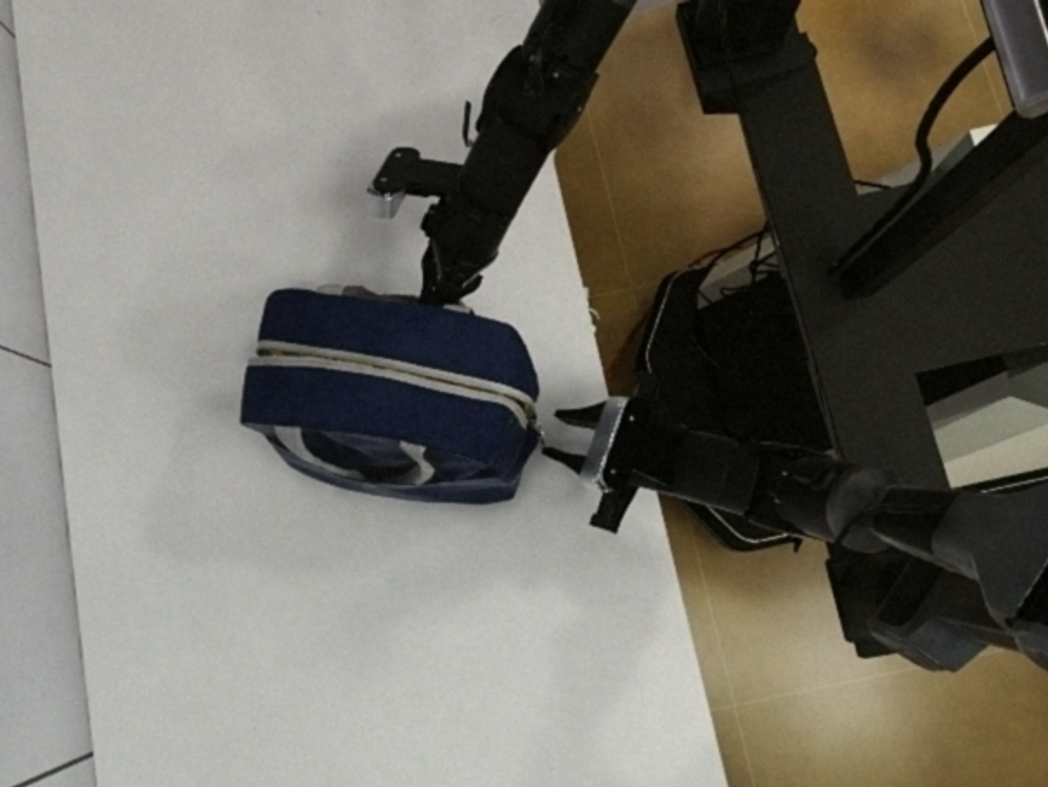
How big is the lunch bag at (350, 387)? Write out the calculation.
Physical size ≈ 25.0 cm
Edges: (246, 372), (536, 415)
Size in pixels = √((536 − 246)² + (415 − 372)²) = 293 px
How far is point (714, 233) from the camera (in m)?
1.638
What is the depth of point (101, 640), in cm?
80.0
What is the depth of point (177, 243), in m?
0.868
